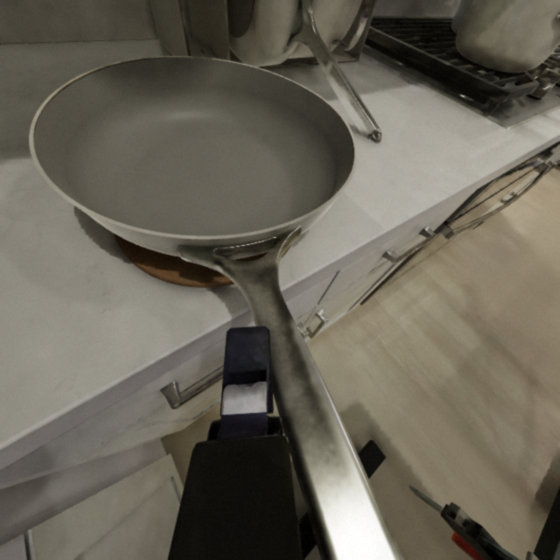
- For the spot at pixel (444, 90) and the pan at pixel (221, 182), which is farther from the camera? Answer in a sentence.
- Measured from the camera, the farther of the spot at pixel (444, 90) and the pan at pixel (221, 182) is the spot at pixel (444, 90).
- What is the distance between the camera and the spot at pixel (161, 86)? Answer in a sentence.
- Along the camera's viewing axis, the spot at pixel (161, 86) is 250 mm out.
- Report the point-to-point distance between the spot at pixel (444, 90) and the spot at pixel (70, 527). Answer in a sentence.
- In the real scene, the spot at pixel (444, 90) and the spot at pixel (70, 527) are separated by 1062 mm, point to point.
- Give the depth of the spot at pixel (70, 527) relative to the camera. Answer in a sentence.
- The estimated depth of the spot at pixel (70, 527) from the camera is 313 mm.
